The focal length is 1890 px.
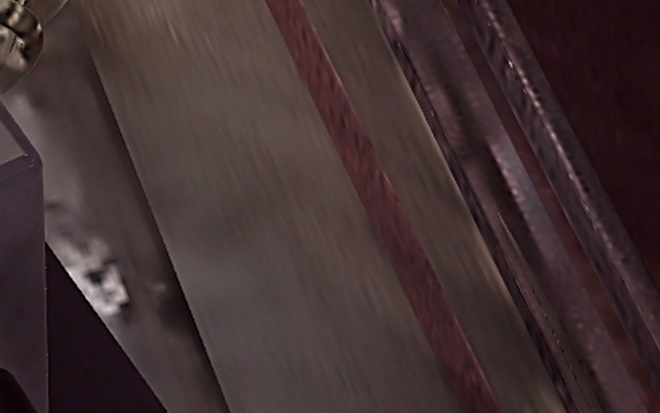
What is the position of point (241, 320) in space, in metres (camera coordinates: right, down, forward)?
(-0.053, 0.069, 1.143)

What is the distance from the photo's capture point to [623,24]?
31.66 inches

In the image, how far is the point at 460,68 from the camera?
0.796m

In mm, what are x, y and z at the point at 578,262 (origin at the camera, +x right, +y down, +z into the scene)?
(112, 25, 850)

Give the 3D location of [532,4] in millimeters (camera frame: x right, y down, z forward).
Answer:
(95, -95, 884)

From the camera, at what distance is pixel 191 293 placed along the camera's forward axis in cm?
123.8

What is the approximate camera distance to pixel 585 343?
0.736 metres

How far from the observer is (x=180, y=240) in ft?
4.049

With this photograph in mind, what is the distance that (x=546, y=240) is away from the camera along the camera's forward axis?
757 millimetres

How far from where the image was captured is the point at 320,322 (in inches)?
39.49

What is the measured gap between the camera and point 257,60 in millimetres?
1002

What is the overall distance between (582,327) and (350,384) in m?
0.260

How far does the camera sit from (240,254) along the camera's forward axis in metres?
1.114
